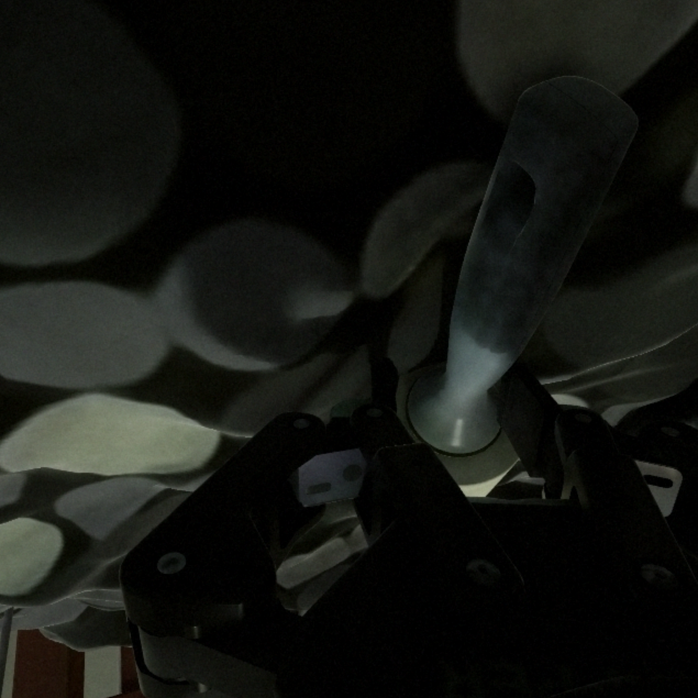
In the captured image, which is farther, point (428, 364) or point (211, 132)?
point (428, 364)

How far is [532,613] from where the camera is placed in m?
0.070

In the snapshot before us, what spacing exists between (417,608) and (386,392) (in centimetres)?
7.1

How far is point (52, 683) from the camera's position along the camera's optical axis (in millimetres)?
639

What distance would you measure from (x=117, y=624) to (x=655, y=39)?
2.292 feet

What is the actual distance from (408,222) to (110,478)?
19.2 centimetres

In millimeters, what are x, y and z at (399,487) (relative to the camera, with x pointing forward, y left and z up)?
(88, -9, -25)

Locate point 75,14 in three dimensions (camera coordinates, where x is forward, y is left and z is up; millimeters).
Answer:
(71, 40, 49)

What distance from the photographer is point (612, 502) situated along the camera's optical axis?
8.5cm

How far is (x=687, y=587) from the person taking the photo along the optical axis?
68 mm

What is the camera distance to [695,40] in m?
0.102

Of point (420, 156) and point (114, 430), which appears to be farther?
point (114, 430)

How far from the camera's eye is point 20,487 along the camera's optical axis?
21.5 cm

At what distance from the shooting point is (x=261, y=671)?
0.069 meters

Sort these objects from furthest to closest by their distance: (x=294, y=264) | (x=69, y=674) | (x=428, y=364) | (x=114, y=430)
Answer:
(x=69, y=674)
(x=428, y=364)
(x=114, y=430)
(x=294, y=264)

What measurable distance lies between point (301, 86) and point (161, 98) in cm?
2.7

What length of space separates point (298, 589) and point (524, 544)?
44.5cm

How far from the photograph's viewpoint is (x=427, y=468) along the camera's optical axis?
9.3 centimetres

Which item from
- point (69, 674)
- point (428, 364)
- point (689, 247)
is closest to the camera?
point (689, 247)

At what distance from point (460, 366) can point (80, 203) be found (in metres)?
0.111

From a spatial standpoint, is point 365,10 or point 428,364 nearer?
point 365,10

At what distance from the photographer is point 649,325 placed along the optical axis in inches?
7.41

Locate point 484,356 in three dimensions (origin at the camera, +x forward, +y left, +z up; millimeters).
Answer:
(137, -39, -2)
